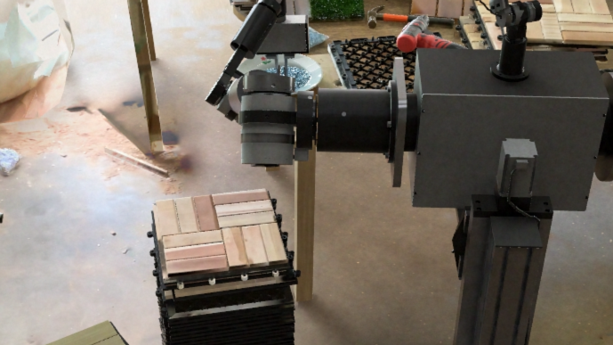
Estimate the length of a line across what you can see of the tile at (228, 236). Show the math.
Real size: about 29.3 cm
Edge pixels: (158, 245), (280, 230)
Apparent size = sqrt((280 - 158)^2 + (245 - 230)^2) = 123 px
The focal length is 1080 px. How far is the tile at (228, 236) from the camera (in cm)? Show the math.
Depth = focal length * real size / apparent size = 1080 * 29.3 / 123 = 257.3 cm
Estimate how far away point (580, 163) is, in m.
1.97
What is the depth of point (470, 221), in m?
1.92
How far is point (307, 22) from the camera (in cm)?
257.8
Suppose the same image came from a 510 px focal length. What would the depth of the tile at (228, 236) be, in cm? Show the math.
Depth = focal length * real size / apparent size = 510 * 29.3 / 123 = 121.5 cm
